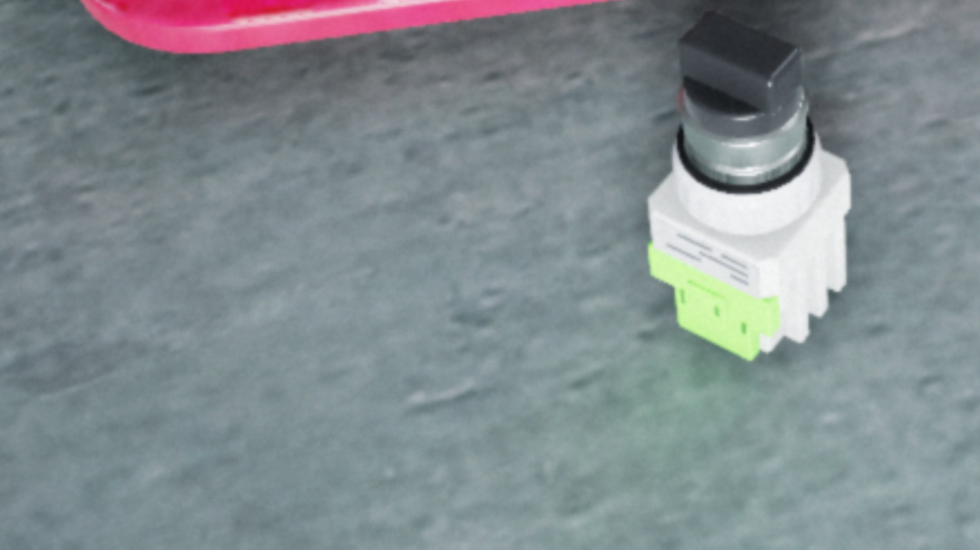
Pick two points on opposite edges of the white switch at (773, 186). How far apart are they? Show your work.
True span: about 3.6 cm
Edges: (664, 180), (850, 191)
Span in the image = sqrt((850 - 664)^2 + (191 - 180)^2) = 186 px
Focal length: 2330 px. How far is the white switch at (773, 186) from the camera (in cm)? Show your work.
Depth = focal length * true span / span in the image = 2330 * 3.6 / 186 = 45.1 cm
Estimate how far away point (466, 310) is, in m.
0.48
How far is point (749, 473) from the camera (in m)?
0.45
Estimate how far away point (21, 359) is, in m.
0.48
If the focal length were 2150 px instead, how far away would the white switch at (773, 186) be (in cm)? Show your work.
Depth = focal length * true span / span in the image = 2150 * 3.6 / 186 = 41.6 cm
